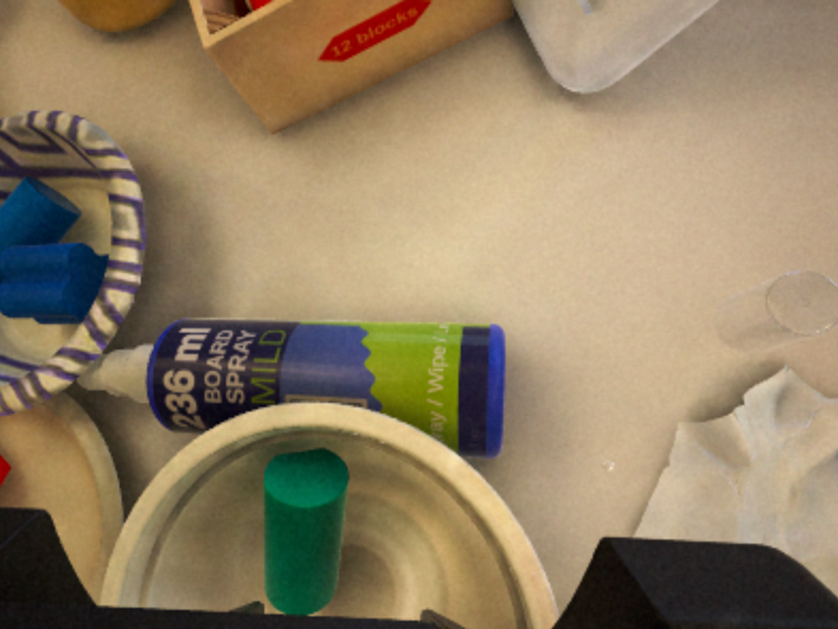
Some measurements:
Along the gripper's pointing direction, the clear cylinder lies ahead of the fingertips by 0.040 m.
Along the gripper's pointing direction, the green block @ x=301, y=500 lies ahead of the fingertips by 0.022 m.
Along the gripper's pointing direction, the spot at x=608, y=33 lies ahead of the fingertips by 0.110 m.
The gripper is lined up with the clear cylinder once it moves 0.139 m right and 0.085 m up.
